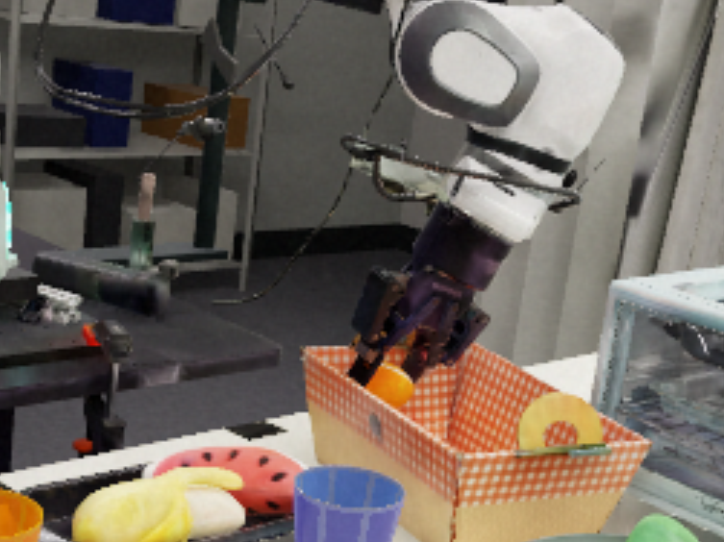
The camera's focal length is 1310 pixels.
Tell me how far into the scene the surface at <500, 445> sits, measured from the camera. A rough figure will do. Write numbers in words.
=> One hundred fifteen centimetres
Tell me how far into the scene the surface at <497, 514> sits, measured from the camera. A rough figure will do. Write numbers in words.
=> Ninety-seven centimetres
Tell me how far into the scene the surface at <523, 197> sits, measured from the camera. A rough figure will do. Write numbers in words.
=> One hundred five centimetres
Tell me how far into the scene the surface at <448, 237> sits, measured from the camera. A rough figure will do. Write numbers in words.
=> One hundred eight centimetres
